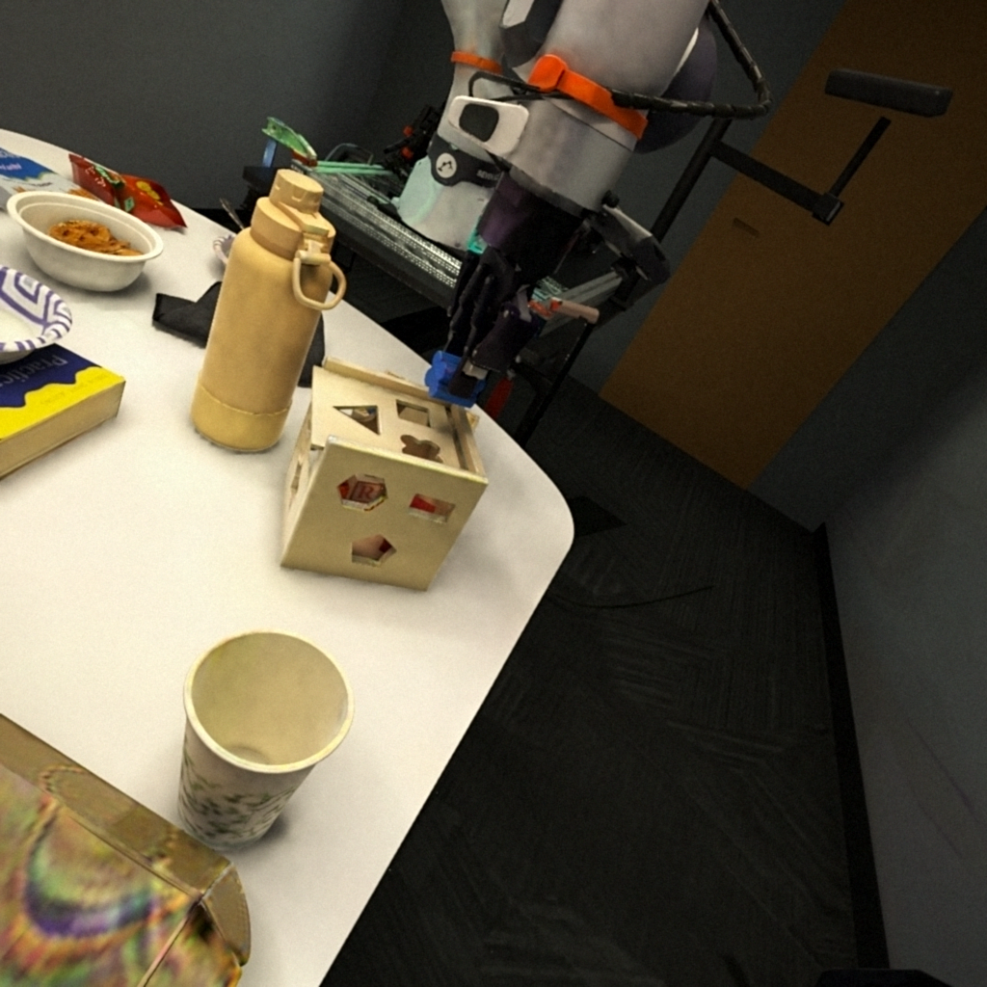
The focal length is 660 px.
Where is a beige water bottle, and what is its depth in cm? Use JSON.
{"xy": [251, 394], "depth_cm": 63.4}
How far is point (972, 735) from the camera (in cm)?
157.0
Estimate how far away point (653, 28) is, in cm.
41.5
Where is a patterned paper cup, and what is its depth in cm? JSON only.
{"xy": [273, 736], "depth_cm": 42.3}
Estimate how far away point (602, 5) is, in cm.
41.4
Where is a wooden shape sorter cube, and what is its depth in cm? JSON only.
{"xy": [377, 443], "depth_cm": 55.5}
